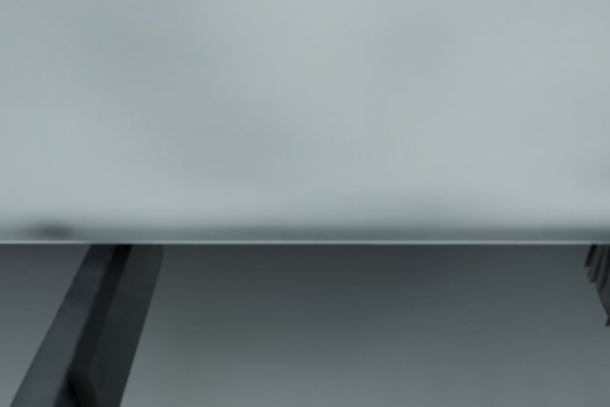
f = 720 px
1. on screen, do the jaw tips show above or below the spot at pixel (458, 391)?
above
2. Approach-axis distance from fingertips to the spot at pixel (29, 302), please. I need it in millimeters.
45 mm
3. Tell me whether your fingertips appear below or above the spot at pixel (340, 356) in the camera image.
above
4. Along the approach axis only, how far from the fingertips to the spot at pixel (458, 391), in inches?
2.8 in
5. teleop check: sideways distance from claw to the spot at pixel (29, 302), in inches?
left 4.4 in
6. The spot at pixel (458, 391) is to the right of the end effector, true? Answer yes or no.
yes
